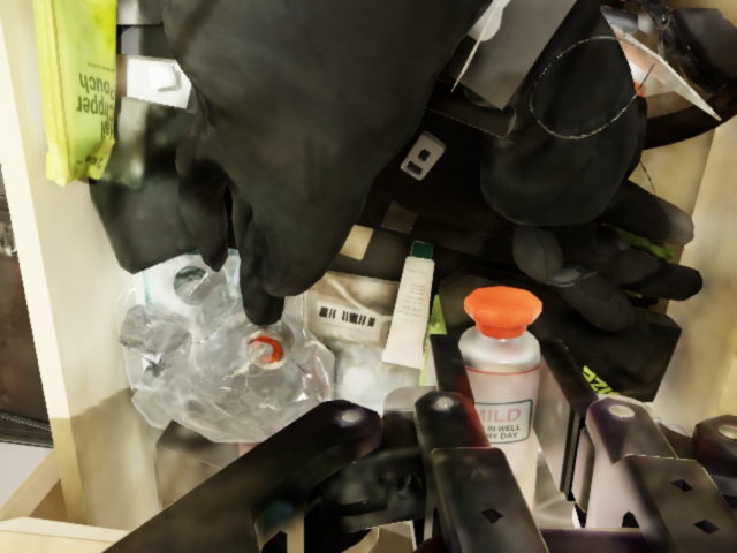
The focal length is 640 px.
### Estimate the distance from the camera to point (623, 254).
Point (623, 254) is at a depth of 28.9 centimetres.

### Give me the direct distance from the green pouch located at (67, 65) to point (655, 301).
The Euclidean distance from the green pouch located at (67, 65) to point (655, 301) measures 30.7 centimetres.

### Determine whether the green pouch located at (67, 65) or point (4, 519) is closer to the camera.
Between the green pouch located at (67, 65) and point (4, 519), the one that comes first in depth is the green pouch located at (67, 65).

### How far away does point (4, 243) sit from the point where this was shot?
By my estimate, point (4, 243) is 77.6 centimetres from the camera.

### quick q: point (324, 168) under 10 centimetres from the cam? Return a boolean.
False

### Tell me the distance between the camera and point (529, 135).
In camera coordinates, point (529, 135) has a depth of 20.2 centimetres.

### Depth to point (101, 165), please.
The camera is separated from point (101, 165) by 32.0 centimetres.

